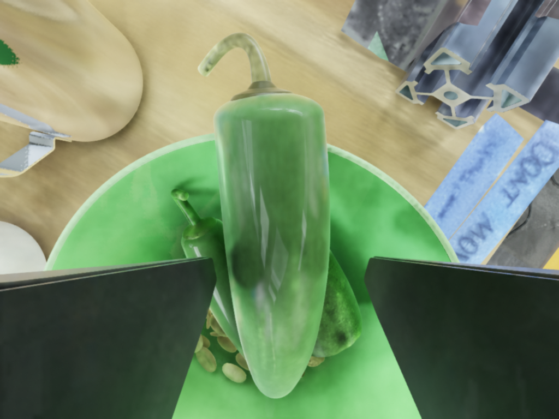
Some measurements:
Prompt: Does the green chilli pepper at (273, 195) fall at a range of less than 30 millimeters from the camera? Answer yes or no.
Response: no

Prompt: For this image, determine the depth of the nuts at (208, 360). [mm] Tell me briefly.
Response: The camera sees the nuts at (208, 360) at a depth of 135 millimeters.

Prompt: Is pixel (7, 165) located more distant from the camera compared to pixel (271, 318)? Answer yes or no.
Response: yes

